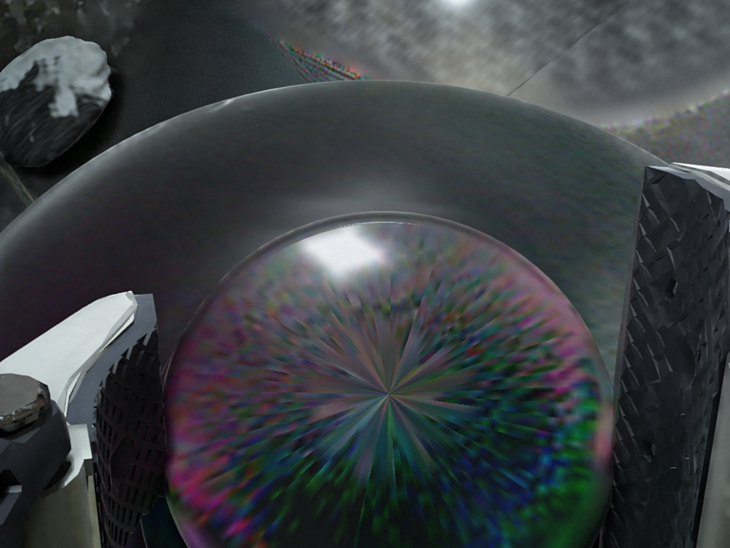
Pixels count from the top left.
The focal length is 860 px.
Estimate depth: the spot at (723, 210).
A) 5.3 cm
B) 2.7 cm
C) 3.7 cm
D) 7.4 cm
D)

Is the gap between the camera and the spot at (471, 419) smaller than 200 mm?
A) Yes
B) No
A)

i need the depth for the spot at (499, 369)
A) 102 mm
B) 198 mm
A)

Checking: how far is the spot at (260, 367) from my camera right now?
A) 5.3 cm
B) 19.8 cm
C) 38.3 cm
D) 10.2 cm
D)

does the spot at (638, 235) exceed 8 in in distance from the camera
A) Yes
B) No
B)

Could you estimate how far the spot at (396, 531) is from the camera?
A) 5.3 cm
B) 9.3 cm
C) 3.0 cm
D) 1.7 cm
B)

